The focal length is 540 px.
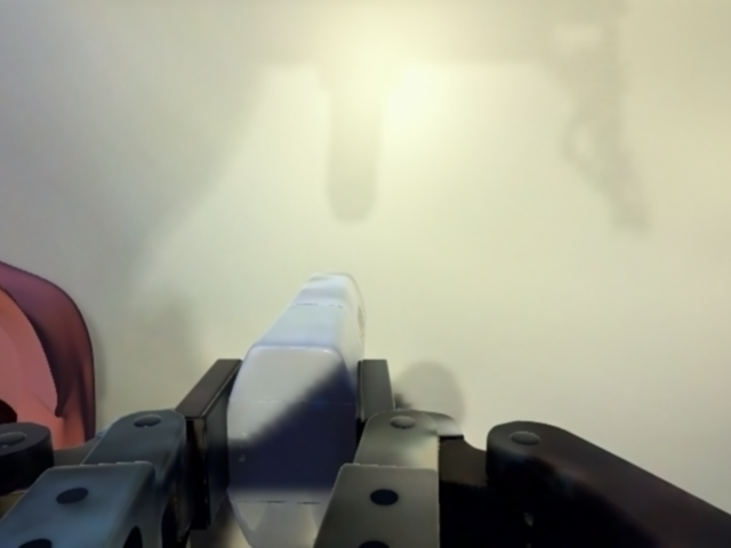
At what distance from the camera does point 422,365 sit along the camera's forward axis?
345mm

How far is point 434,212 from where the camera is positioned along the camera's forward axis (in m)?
0.331

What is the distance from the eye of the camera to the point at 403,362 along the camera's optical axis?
1.130 ft

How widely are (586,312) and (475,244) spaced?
8.3 centimetres

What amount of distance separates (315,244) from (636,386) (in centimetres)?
22.6

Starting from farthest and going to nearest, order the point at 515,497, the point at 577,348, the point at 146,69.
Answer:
the point at 577,348 > the point at 146,69 > the point at 515,497

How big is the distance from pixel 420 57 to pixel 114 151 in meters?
0.191

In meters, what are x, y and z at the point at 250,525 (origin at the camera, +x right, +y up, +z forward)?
(-0.024, -0.053, 0.114)

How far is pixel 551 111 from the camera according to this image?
32.4 cm

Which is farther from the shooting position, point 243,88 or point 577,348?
point 577,348

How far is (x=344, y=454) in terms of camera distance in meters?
0.111

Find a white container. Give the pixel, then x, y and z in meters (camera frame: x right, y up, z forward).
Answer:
(338,287), at (-0.009, -0.004, 0.183)

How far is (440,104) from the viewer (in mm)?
323

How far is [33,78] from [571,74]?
318mm

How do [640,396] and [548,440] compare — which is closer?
[548,440]

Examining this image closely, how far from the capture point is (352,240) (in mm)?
333

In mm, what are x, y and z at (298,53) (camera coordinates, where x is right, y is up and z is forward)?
(-39, 130, 317)

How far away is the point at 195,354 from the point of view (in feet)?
1.119
